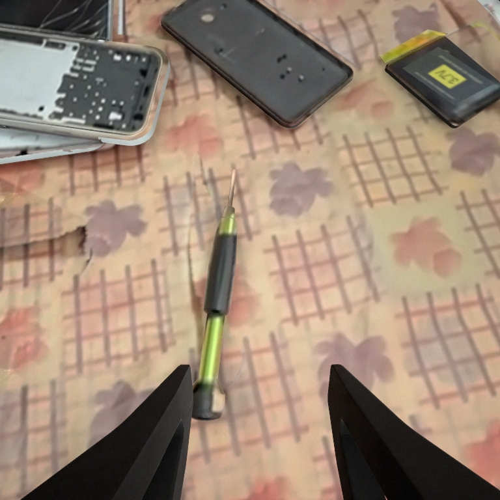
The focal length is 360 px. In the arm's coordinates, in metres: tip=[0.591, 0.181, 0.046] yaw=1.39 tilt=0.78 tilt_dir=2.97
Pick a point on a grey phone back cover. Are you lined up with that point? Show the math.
Grey phone back cover: at (286, 67)
Where the gripper would land if lowered straight down: (259, 381)
Error right in the image: about 0.020 m
Error up in the image: about 0.198 m
Image right, in the arm's axes = (cos(yaw), sin(yaw)) = (cos(1.39), sin(1.39)) = (0.180, 0.984)
Image up, in the arm's axes = (-sin(yaw), cos(yaw)) = (-0.984, 0.180)
Move = error right * image right + error up * image up = 0.020 * (0.180, 0.984) + 0.198 * (-0.984, 0.180) = (-0.191, 0.055) m
Goal = tip + move = (0.591, 0.181) + (-0.191, 0.055) = (0.400, 0.236) m
Length of the move = sqrt((-0.191)^2 + 0.055^2) = 0.199 m
Lined up (within 0.02 m)? 0.199 >= 0.02, so no
